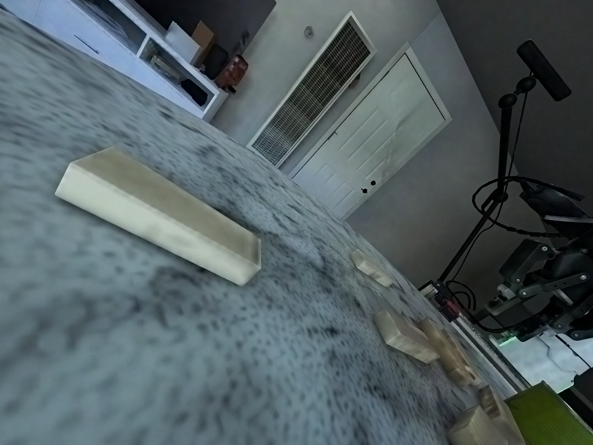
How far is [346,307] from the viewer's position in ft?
0.57

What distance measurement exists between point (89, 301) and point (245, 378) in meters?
0.05

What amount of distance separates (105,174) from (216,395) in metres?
0.08

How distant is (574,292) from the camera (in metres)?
0.27

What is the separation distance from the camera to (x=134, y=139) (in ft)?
0.43

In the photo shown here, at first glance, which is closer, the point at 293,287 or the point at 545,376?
the point at 293,287

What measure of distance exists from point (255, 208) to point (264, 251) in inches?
2.10

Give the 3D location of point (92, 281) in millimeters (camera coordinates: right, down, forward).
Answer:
(-59, 17, 64)

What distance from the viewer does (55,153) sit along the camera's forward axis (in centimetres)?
8.7

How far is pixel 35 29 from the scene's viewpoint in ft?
0.47

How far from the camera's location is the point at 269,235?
170 mm

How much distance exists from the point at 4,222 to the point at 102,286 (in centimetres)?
2.9

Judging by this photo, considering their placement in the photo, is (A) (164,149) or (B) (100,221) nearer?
(B) (100,221)

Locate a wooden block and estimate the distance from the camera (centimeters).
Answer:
(87,178), 7.2 centimeters

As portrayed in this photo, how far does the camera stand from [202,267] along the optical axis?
0.10 metres

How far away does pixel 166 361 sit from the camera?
0.06m

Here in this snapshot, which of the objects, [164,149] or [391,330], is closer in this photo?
[164,149]

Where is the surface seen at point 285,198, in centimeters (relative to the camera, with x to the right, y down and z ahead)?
(-1.4, -3.0, 28.0)
